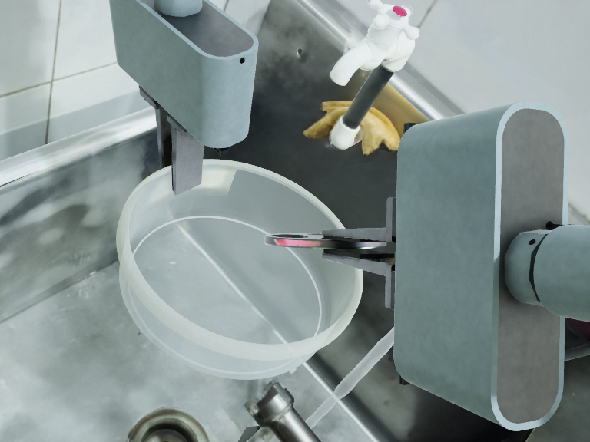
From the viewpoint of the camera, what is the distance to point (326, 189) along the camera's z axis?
0.90 metres

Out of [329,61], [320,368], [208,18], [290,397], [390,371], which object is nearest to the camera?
[208,18]

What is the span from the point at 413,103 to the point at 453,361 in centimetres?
49.5

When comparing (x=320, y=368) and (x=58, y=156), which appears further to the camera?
(x=320, y=368)

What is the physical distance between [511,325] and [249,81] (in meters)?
0.26

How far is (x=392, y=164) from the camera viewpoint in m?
0.81

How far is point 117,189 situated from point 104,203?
2.9 cm

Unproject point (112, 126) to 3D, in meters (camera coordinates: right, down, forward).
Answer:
(-0.240, -0.125, 0.822)

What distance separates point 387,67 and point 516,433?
529mm

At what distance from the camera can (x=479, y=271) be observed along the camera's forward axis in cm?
30.1

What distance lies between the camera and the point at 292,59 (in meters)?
0.85

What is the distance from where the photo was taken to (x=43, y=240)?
87.1 centimetres

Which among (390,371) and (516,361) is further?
(390,371)

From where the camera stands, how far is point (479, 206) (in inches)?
11.88

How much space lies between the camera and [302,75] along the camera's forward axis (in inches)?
33.60

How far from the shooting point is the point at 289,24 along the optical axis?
0.84 metres

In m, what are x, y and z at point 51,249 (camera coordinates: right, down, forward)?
(-0.353, 0.041, 0.907)
